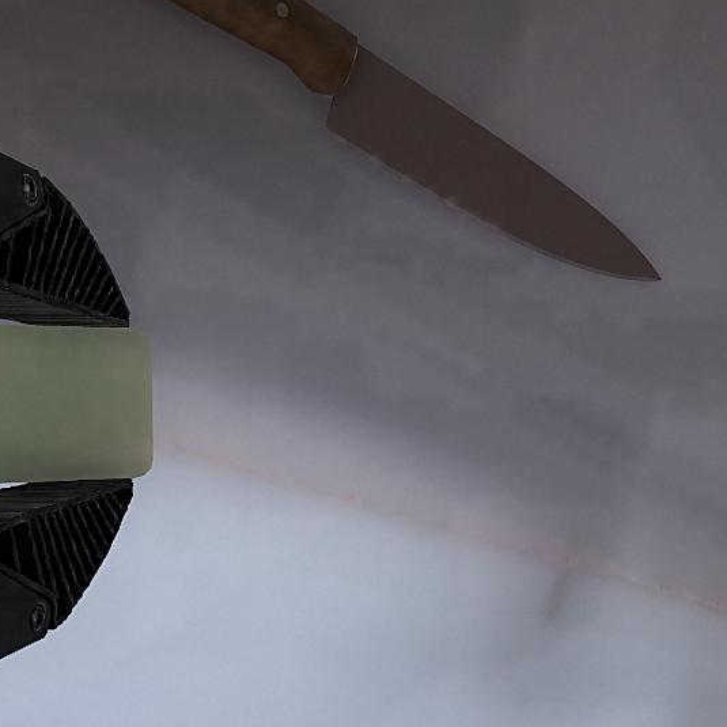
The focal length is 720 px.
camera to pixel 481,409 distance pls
Maybe 12.3 in.
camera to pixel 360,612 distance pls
Maybe 11.0 in.
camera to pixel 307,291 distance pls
Maybe 10.8 in.
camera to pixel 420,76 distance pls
Maybe 11.9 in.
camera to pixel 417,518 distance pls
Maybe 11.6 in.
